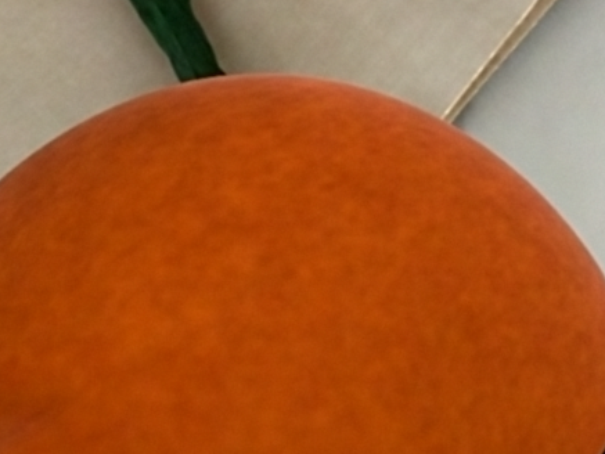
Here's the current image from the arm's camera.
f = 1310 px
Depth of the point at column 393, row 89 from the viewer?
~33.4 centimetres
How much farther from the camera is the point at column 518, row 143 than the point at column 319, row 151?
~23.8 centimetres
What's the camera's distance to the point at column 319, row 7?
~34.6 centimetres
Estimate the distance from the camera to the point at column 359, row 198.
~11.4 centimetres
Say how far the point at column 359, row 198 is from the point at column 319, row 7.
~23.8 centimetres
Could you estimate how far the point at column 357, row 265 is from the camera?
~11.0 centimetres
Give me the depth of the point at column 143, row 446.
~9.9 centimetres
